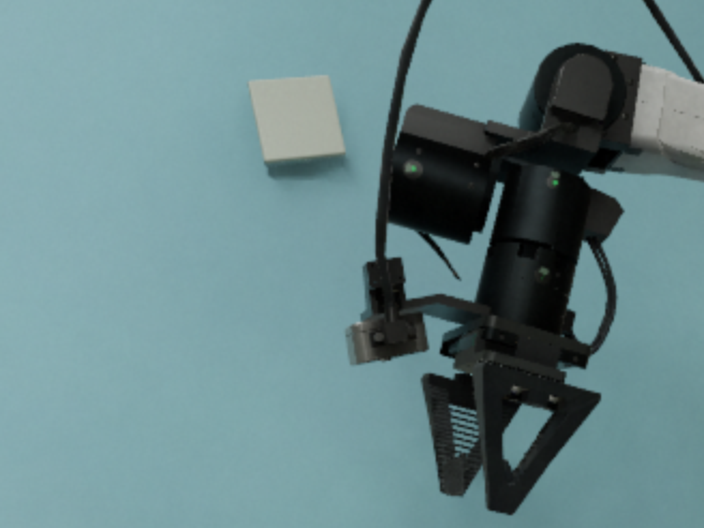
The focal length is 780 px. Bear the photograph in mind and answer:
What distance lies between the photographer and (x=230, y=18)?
82.8cm

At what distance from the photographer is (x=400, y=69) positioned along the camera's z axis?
15.12 inches

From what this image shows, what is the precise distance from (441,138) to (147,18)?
1.431ft

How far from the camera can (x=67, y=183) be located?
76.8 centimetres

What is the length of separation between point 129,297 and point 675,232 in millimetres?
585

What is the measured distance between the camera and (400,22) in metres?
0.859

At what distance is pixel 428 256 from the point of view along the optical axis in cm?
81.0

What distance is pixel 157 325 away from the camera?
754 millimetres

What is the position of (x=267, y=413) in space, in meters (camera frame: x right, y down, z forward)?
(-0.077, 0.142, 0.752)

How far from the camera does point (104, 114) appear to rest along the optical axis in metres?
0.787

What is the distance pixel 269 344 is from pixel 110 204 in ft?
0.615

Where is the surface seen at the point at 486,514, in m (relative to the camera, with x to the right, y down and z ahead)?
(0.136, 0.255, 0.763)

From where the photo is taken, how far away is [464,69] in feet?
2.825

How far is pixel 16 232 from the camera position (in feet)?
2.468

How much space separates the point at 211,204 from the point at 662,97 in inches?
17.85

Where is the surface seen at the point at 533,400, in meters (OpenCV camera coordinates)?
(0.095, 0.071, 0.394)

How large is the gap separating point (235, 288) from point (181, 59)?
0.739 ft
